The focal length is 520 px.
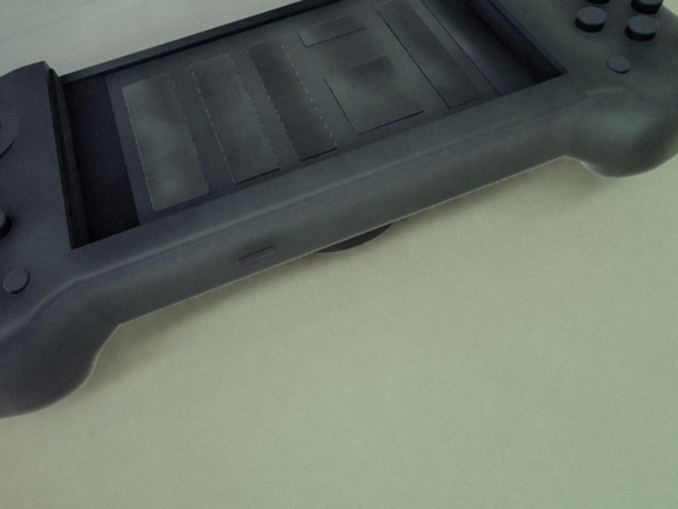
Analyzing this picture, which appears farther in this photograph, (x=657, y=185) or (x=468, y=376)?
(x=657, y=185)

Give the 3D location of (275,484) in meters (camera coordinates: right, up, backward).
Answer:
(-0.017, -0.062, -0.142)

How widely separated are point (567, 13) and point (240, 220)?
104 mm

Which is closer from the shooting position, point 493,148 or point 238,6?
point 493,148

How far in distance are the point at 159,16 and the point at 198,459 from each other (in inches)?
7.21

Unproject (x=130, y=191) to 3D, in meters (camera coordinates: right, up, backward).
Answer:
(-0.051, 0.016, -0.128)

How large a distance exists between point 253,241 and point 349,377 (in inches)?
2.32

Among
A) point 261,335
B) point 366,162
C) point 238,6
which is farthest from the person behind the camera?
point 238,6

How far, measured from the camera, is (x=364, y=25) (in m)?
0.154

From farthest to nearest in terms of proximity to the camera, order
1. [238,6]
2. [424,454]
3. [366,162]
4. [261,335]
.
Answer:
[238,6] > [261,335] > [424,454] > [366,162]

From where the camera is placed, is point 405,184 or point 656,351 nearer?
point 405,184

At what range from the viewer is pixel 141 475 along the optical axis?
0.145m

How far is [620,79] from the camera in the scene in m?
0.125

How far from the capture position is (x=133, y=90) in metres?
0.146

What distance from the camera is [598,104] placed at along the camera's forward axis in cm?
12.6

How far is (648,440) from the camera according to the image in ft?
0.461

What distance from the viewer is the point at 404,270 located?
0.567ft

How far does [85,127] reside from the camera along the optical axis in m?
0.141

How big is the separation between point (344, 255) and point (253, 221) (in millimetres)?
67

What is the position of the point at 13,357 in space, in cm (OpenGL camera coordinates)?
(-6.7, -2.1, -10.6)

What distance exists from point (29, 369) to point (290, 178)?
6.9cm

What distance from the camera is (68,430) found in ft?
0.503

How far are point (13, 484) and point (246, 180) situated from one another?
4.32 inches
